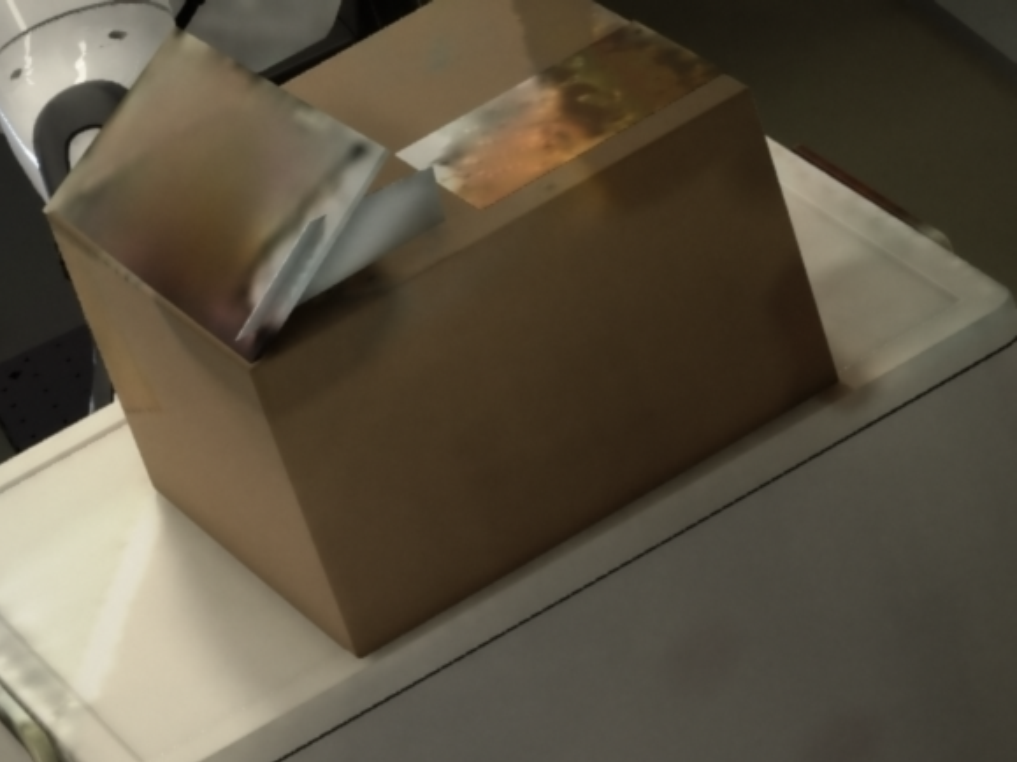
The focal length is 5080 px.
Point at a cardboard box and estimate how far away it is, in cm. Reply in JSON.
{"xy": [397, 388], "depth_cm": 216.4}
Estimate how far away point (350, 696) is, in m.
2.205
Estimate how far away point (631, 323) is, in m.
2.202
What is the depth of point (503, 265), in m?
2.163
